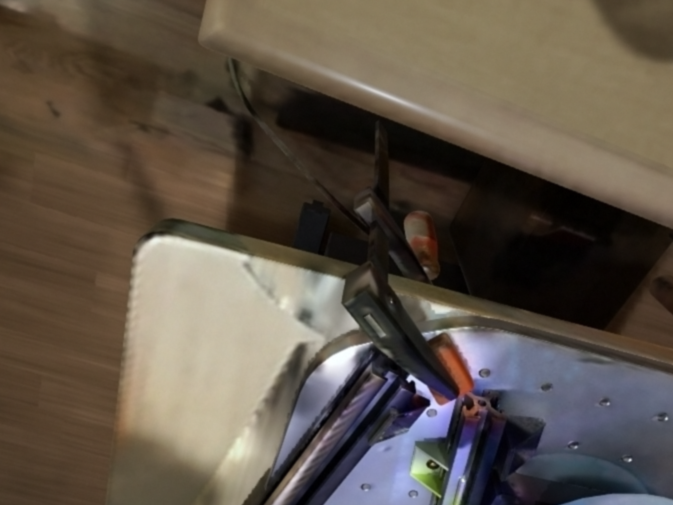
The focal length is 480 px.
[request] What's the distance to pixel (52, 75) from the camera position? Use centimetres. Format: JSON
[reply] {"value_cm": 97.9}
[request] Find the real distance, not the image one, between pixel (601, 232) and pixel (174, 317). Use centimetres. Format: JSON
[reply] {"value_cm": 62.8}
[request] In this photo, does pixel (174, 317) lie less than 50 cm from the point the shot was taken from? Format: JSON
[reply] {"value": true}
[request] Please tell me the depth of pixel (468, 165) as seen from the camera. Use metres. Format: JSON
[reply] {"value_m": 1.008}
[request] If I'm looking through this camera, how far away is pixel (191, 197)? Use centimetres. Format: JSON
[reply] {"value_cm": 108.6}
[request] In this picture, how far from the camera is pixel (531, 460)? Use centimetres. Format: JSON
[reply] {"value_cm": 33.1}
